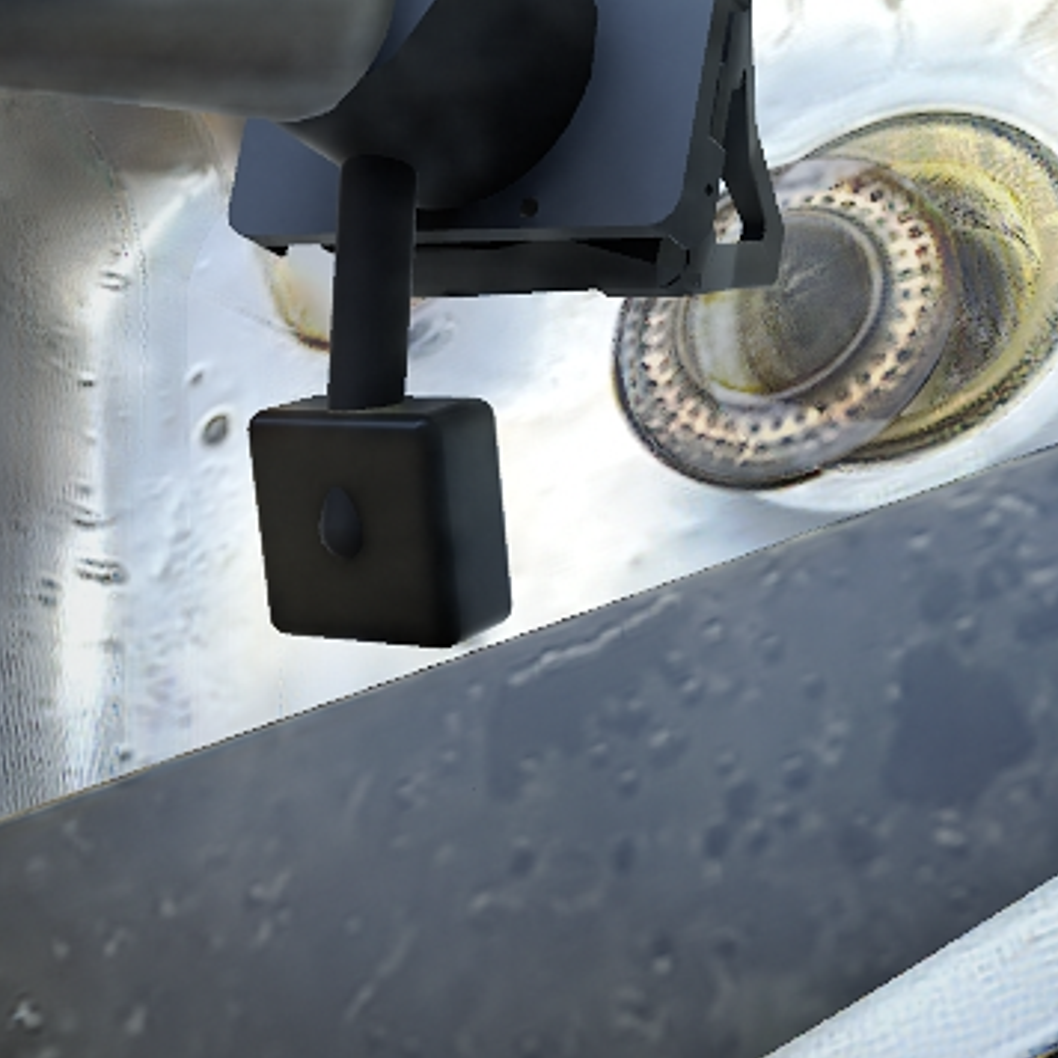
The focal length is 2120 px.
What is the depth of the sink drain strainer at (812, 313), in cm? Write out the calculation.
True size: about 8.6 cm
Edges: (665, 451), (932, 202)
Size in the image = sqrt((932 - 665)^2 + (451 - 202)^2) = 365 px
Distance from the camera = focal length * true size / size in the image = 2120 * 8.6 / 365 = 50.0 cm
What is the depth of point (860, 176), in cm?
51.2
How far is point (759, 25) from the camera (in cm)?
55.0
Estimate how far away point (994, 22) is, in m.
0.516
